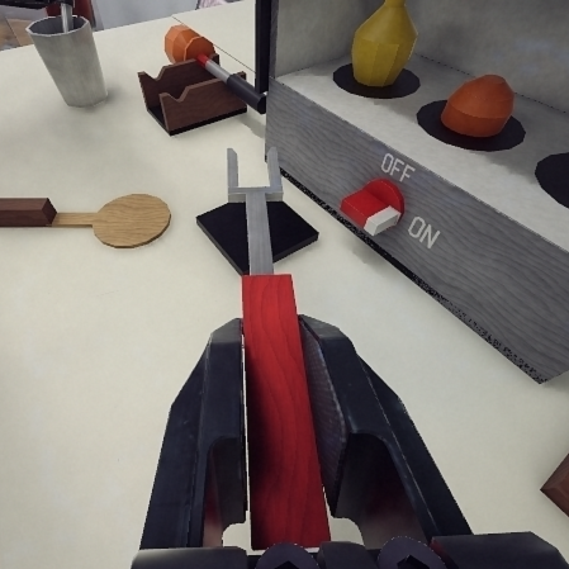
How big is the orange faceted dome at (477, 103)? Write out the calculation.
Physical size ≈ 3.8 cm
Opposite edges: (454, 92), (508, 119)
Apparent size = sqrt((508 - 454)^2 + (119 - 92)^2) = 60 px
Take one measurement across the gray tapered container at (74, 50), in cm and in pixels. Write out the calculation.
Physical size ≈ 6.5 cm
Opposite edges: (48, 72), (96, 46)
Apparent size = sqrt((96 - 48)^2 + (72 - 46)^2) = 55 px
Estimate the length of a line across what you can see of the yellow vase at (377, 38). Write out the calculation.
Physical size ≈ 4.4 cm
Opposite edges: (360, 27), (409, 59)
Apparent size = sqrt((409 - 360)^2 + (59 - 27)^2) = 59 px
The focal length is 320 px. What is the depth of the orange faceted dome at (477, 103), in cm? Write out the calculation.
Distance from the camera = focal length * physical size / apparent size = 320 * 3.8 / 60 = 20.3 cm
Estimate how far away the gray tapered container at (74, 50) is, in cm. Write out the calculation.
Distance from the camera = focal length * physical size / apparent size = 320 * 6.5 / 55 = 37.8 cm
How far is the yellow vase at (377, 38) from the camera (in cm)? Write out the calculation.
Distance from the camera = focal length * physical size / apparent size = 320 * 4.4 / 59 = 23.9 cm
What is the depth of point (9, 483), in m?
0.177
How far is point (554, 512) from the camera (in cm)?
16.6
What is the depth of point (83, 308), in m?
0.242
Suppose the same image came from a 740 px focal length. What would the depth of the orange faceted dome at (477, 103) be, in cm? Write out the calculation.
Distance from the camera = focal length * physical size / apparent size = 740 * 3.8 / 60 = 46.9 cm
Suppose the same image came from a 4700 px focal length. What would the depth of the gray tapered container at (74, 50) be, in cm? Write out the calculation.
Distance from the camera = focal length * physical size / apparent size = 4700 * 6.5 / 55 = 555.5 cm
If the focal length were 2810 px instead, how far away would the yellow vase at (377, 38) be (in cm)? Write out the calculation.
Distance from the camera = focal length * physical size / apparent size = 2810 * 4.4 / 59 = 209.6 cm
